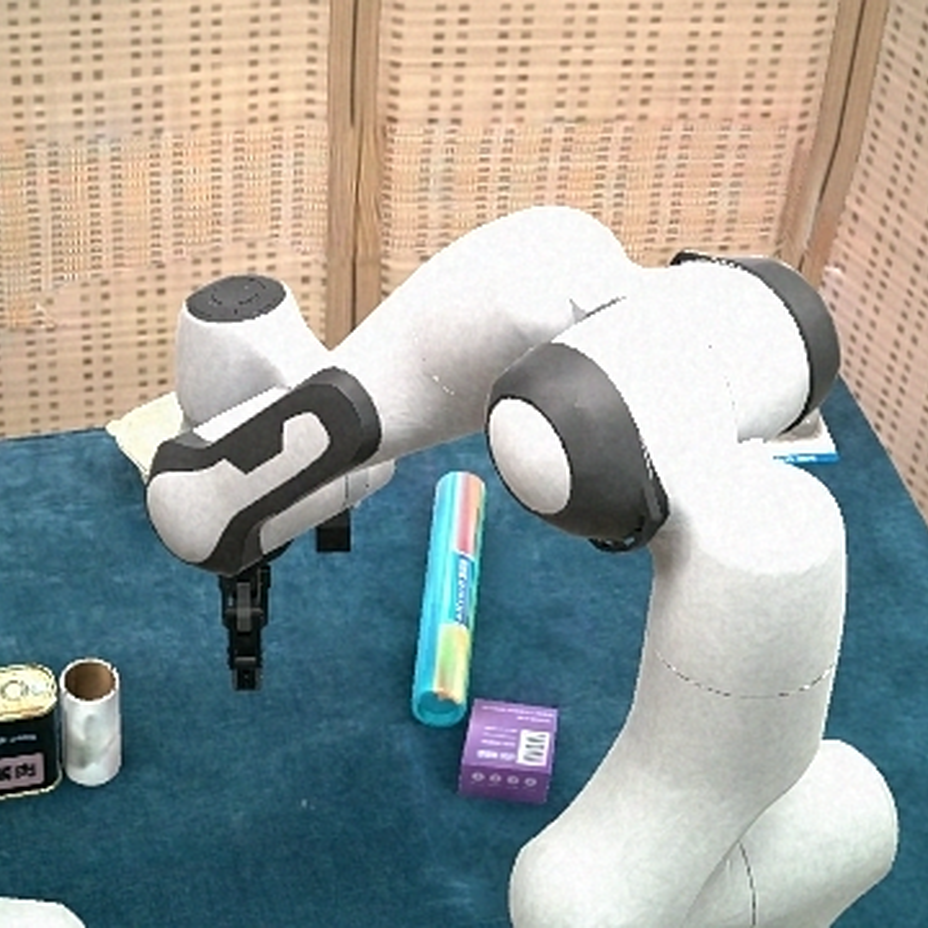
How wide is the small purple box at x=498, y=738 from the gripper's point of view?
The physical width of the small purple box at x=498, y=738 comes out to 0.07 m.

depth from camera for the white cardboard tube at x=99, y=699
The distance between the lens and the white cardboard tube at x=99, y=699 is 2.02 m.

From this vantage point, how far off is the small purple box at x=498, y=738?
The distance between the lens and the small purple box at x=498, y=738 is 2.09 m.

